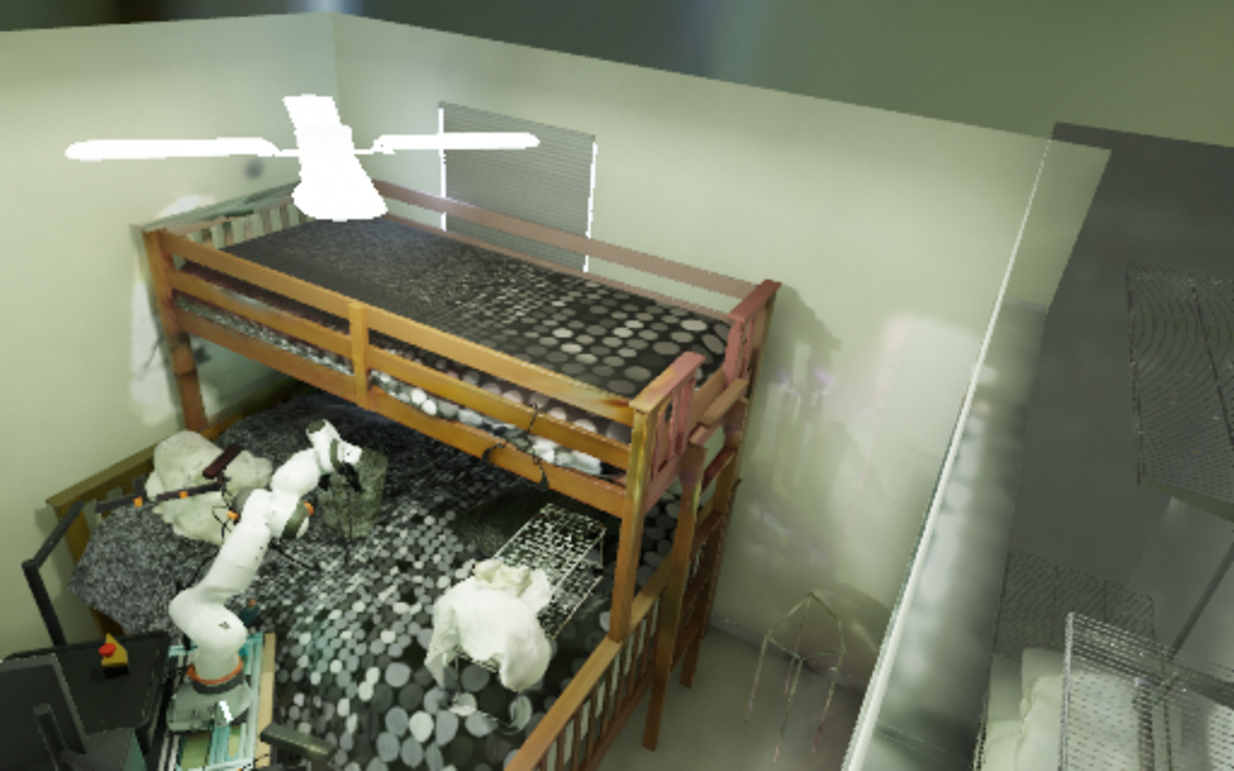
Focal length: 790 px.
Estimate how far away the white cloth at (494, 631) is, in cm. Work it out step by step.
Real span: about 33.4 cm
Edge pixels: (433, 631), (542, 631)
Apparent span = 542 - 433 = 109 px
Distance = focal length * real span / apparent span = 790 * 33.4 / 109 = 242.1 cm
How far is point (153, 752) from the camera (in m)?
2.186
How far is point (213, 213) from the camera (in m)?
3.057
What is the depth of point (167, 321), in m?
3.040
